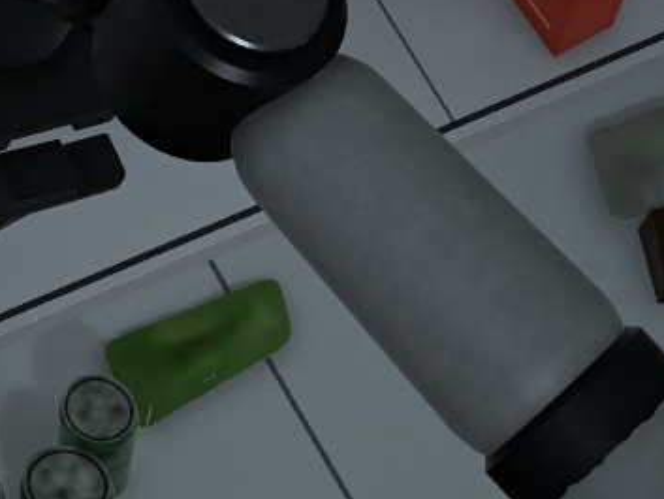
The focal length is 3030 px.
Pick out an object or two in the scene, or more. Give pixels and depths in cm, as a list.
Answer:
- green packet [185,353]: 221.1 cm

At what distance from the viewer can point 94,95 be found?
1.039 meters

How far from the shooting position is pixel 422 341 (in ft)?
2.927

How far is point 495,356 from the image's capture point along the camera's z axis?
88.4 centimetres

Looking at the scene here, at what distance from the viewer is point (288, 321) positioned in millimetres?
2237

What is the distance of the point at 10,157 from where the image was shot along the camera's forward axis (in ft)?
3.416

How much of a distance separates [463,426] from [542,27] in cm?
87.1

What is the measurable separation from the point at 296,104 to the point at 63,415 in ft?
3.941

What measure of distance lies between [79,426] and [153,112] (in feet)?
3.871

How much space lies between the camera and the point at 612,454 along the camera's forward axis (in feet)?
2.887

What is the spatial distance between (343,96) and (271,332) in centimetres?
133.9

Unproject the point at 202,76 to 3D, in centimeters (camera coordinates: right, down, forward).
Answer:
(-3.8, -5.1, 88.5)

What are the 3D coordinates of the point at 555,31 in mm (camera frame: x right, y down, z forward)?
(128, -124, 1736)

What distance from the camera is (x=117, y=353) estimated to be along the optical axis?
2.207 meters

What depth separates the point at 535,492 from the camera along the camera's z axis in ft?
2.929
